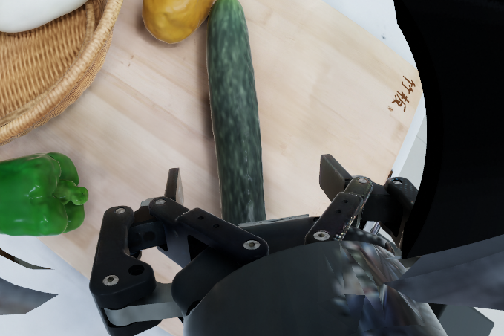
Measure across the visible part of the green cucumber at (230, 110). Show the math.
True size ~ 3.7 cm
Opposite edges: (210, 112), (258, 108)
Size in pixels = sqrt((258 - 210)**2 + (112 - 108)**2) = 48 px
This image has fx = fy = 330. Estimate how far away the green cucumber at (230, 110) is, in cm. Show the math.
Depth = focal length * true size / size in pixels = 330 * 3.7 / 48 = 25.4 cm
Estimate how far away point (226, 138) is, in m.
0.248
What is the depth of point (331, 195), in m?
0.181
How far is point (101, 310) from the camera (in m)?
0.102
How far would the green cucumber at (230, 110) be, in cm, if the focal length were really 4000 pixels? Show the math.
Depth = focal length * true size / size in pixels = 4000 * 3.7 / 48 = 308.3 cm
